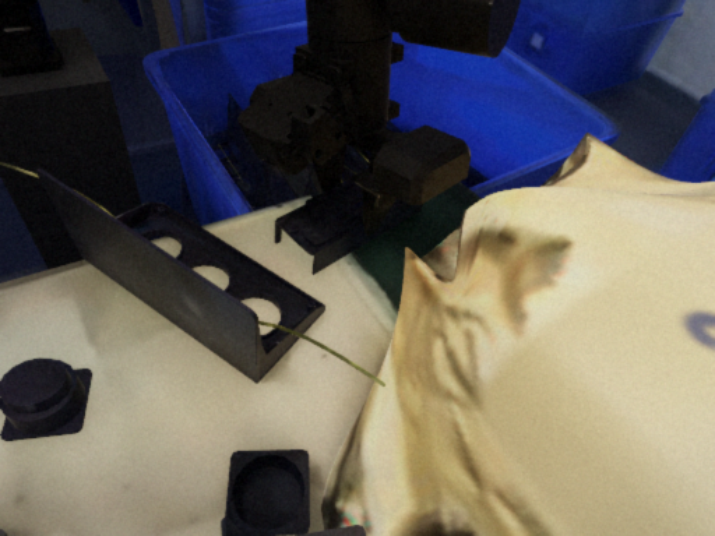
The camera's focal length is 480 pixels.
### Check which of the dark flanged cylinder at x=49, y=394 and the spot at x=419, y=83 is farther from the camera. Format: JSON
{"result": "spot at x=419, y=83"}

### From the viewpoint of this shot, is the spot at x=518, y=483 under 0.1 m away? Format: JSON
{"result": false}

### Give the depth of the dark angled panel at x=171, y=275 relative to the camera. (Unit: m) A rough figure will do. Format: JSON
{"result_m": 0.29}

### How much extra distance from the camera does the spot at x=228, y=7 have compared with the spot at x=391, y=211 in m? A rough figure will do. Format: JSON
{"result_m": 0.56}

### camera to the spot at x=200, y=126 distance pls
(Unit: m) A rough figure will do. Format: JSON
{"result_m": 0.84}

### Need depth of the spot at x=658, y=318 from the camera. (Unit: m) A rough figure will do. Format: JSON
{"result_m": 0.19}

